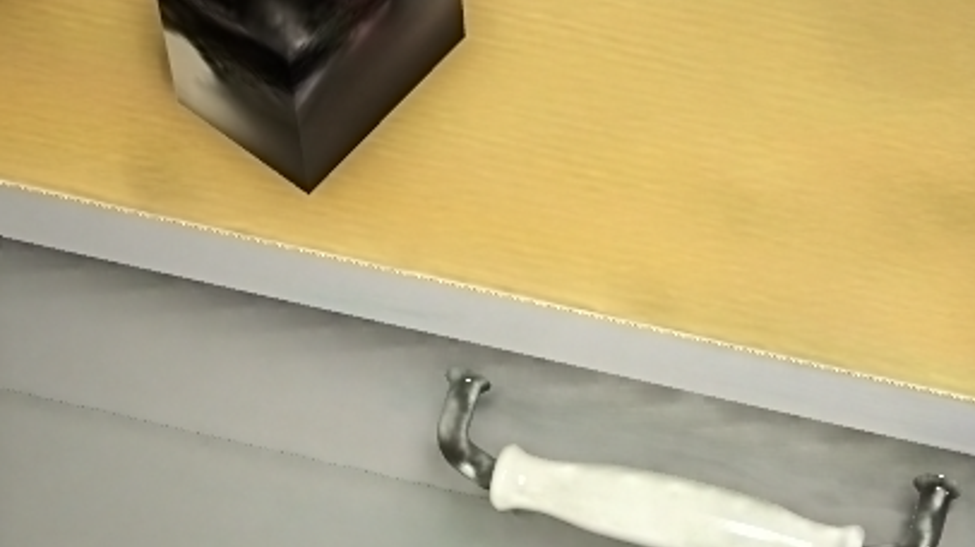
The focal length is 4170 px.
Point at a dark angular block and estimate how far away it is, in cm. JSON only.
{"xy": [310, 15], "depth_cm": 99.4}
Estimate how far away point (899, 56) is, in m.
1.07
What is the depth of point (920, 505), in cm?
110.9
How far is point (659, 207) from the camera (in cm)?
104.8
